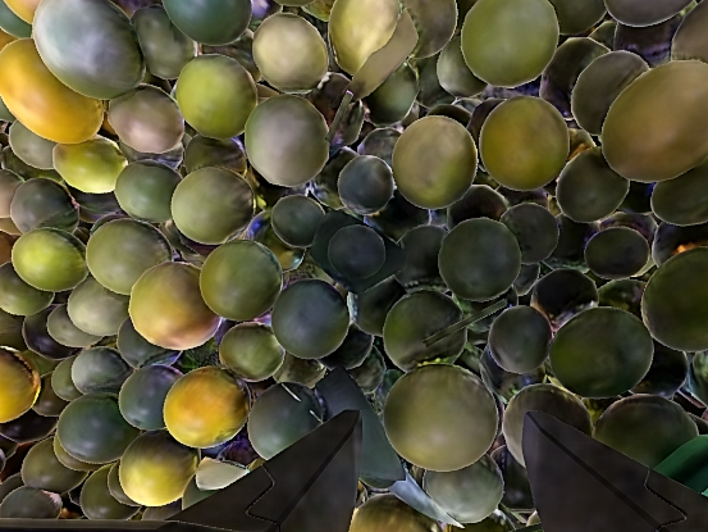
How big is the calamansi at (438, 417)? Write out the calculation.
Real size ≈ 2.7 cm
Edges: (383, 417), (498, 417)
Size in pixels = 498 − 383 = 115 px
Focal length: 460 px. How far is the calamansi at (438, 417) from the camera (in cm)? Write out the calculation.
Distance = focal length × real size ÷ size in pixels = 460 × 2.7 ÷ 115 = 10.8 cm
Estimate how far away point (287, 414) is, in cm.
11.3
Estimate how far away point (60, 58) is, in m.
0.11
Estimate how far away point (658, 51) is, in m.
0.12
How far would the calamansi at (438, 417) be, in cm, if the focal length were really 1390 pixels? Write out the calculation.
Distance = focal length × real size ÷ size in pixels = 1390 × 2.7 ÷ 115 = 32.6 cm
